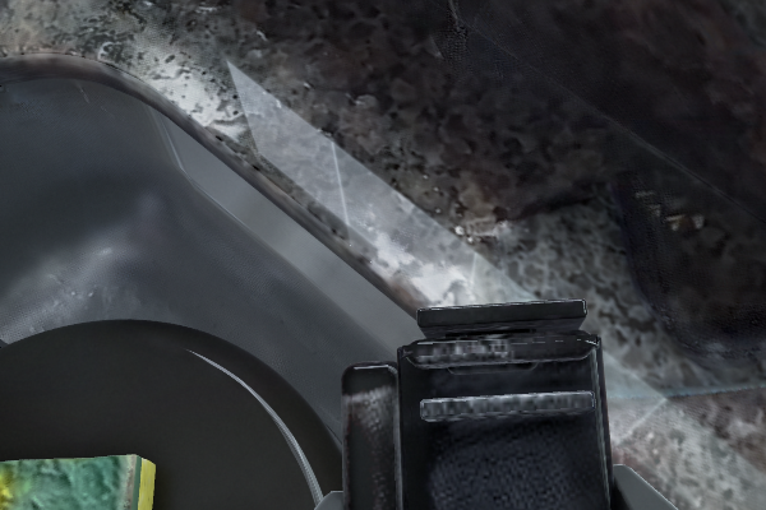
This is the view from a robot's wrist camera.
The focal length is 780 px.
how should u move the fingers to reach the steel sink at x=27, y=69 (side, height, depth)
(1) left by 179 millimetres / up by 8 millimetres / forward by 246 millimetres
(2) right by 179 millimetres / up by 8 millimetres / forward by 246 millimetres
1
